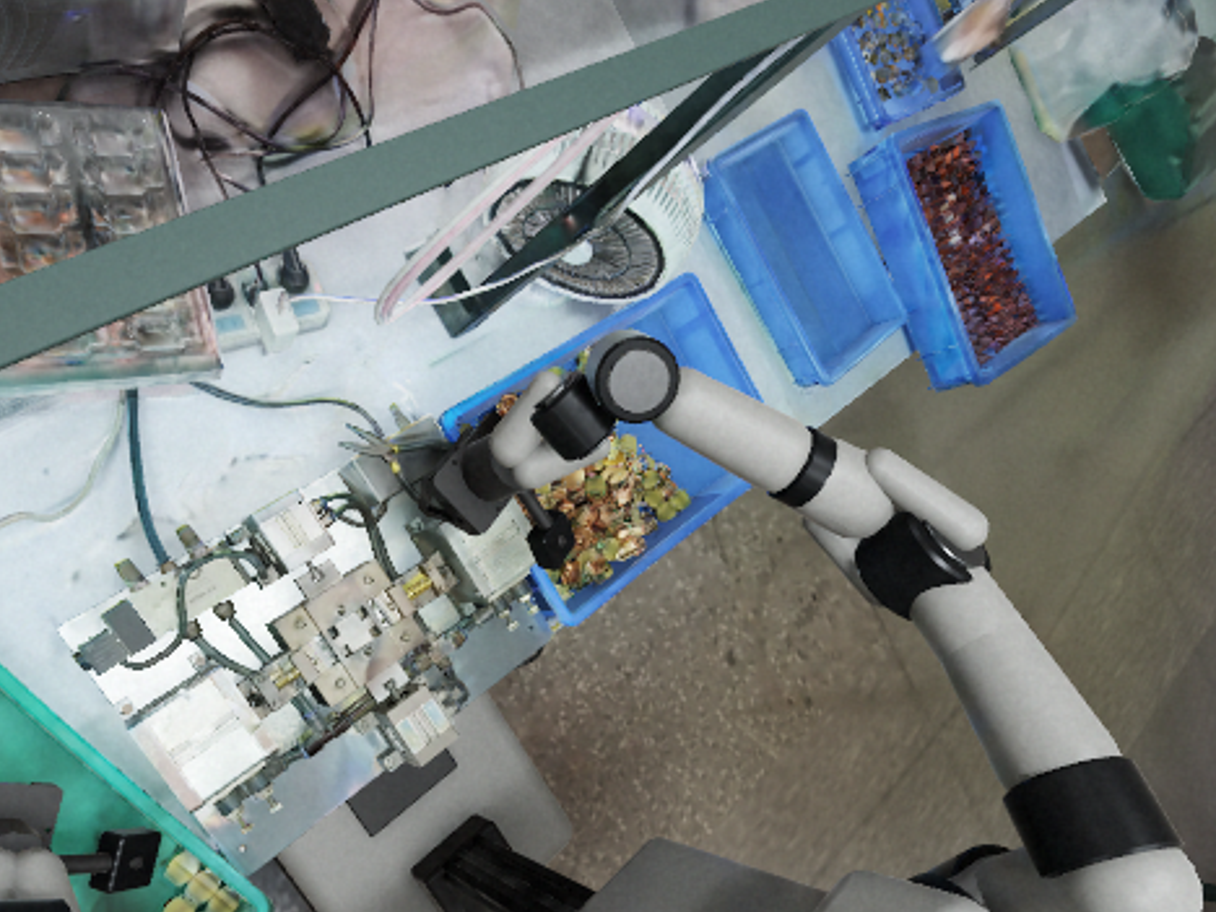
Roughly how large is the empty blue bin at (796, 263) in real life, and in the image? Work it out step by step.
Actual size ≈ 37.3 cm
Edge pixels: (743, 139), (856, 365)
Apparent size = √((856 - 743)² + (365 - 139)²) = 253 px
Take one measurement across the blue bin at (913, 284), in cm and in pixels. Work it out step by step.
Actual size ≈ 43.0 cm
Edge pixels: (919, 125), (1007, 370)
Apparent size = √((1007 - 919)² + (370 - 125)²) = 260 px
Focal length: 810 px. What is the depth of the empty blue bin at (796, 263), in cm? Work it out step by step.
Distance from the camera = focal length · actual size / apparent size = 810 · 37.3 / 253 = 119.4 cm
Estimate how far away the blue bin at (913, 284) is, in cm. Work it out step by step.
Distance from the camera = focal length · actual size / apparent size = 810 · 43.0 / 260 = 134.0 cm
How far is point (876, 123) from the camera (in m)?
1.388
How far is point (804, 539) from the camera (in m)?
2.236
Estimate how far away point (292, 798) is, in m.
0.824
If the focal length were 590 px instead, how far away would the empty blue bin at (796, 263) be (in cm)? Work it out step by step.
Distance from the camera = focal length · actual size / apparent size = 590 · 37.3 / 253 = 87.0 cm
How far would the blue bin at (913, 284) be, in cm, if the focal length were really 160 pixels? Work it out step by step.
Distance from the camera = focal length · actual size / apparent size = 160 · 43.0 / 260 = 26.5 cm
